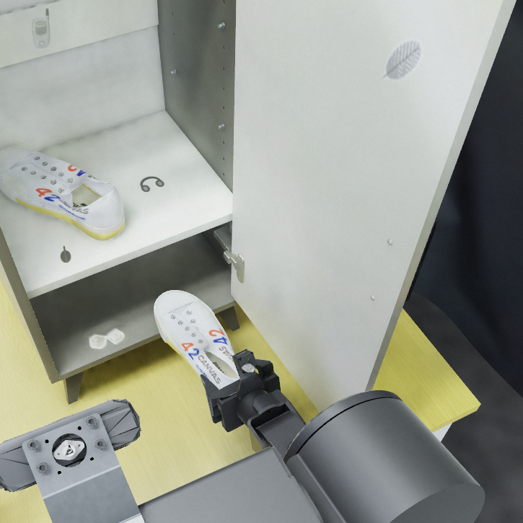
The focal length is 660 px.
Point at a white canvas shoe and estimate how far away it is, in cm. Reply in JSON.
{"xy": [104, 211], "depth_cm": 97.3}
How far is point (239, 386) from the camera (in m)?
0.96
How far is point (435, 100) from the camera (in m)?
0.56
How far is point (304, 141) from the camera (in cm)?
77.4
